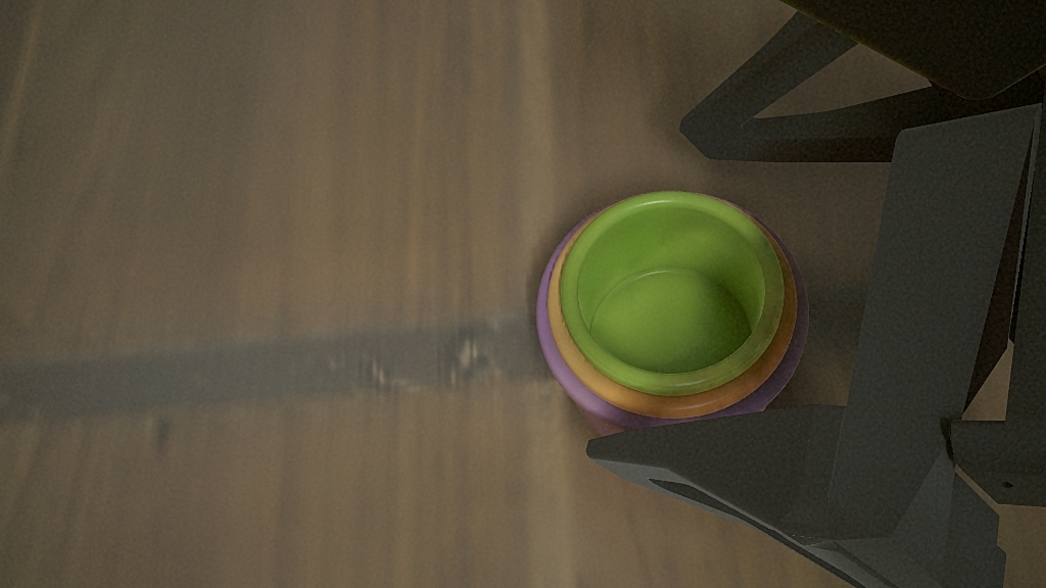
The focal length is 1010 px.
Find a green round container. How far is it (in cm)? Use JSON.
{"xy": [695, 292], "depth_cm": 26.3}
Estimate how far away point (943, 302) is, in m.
0.148
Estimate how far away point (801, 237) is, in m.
0.279
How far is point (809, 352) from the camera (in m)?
0.265
